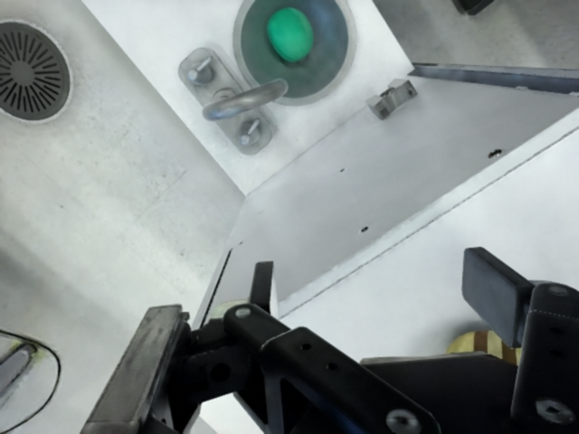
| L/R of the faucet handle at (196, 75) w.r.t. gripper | left |
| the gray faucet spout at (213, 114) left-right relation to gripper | left |
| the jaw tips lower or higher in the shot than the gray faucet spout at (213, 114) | lower |
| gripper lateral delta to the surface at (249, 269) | left 62 mm |
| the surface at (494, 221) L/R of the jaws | right |
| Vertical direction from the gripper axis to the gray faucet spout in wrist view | up |
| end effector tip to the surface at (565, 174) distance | 132 mm |
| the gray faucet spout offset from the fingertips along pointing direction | 287 mm |
